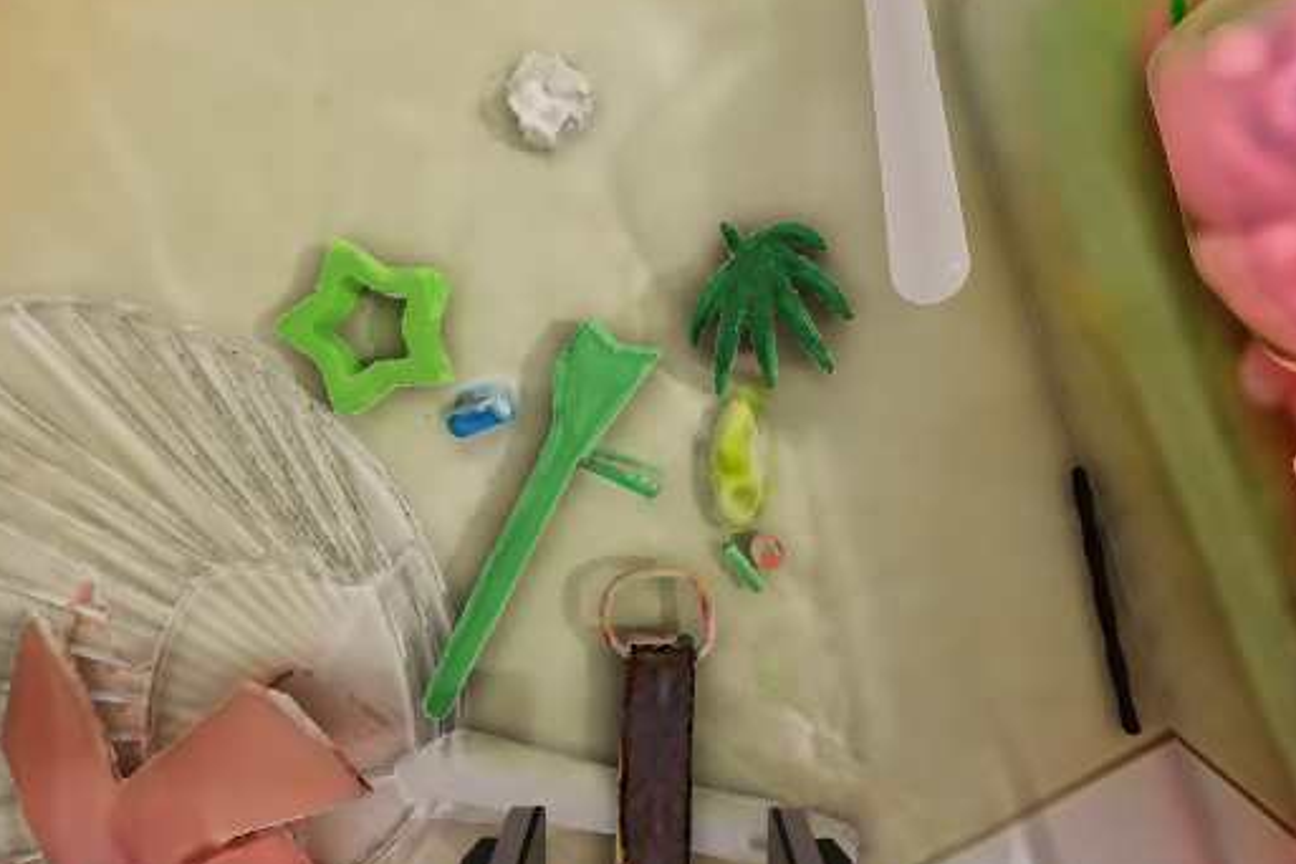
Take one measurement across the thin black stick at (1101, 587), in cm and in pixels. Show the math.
Physical size ~ 8.1 cm
Edges: (1076, 465), (1131, 734)
Size in the image = sqrt((1131 - 1076)**2 + (734 - 465)**2) = 275 px
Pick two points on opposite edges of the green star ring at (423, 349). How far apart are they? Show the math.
Physical size ~ 4.2 cm
Edges: (343, 414), (389, 267)
Size in the image = sqrt((389 - 343)**2 + (414 - 267)**2) = 154 px
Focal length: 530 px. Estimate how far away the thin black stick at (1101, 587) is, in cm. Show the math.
Distance = focal length * physical size / size in the image = 530 * 8.1 / 275 = 15.6 cm
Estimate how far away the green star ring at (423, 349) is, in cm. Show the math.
Distance = focal length * physical size / size in the image = 530 * 4.2 / 154 = 14.5 cm
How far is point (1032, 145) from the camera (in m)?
0.14
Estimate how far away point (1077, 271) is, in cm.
13.7
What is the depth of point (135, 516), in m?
0.16
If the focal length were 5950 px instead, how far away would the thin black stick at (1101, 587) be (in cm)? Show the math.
Distance = focal length * physical size / size in the image = 5950 * 8.1 / 275 = 175.3 cm
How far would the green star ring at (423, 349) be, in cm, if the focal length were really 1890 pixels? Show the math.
Distance = focal length * physical size / size in the image = 1890 * 4.2 / 154 = 51.5 cm
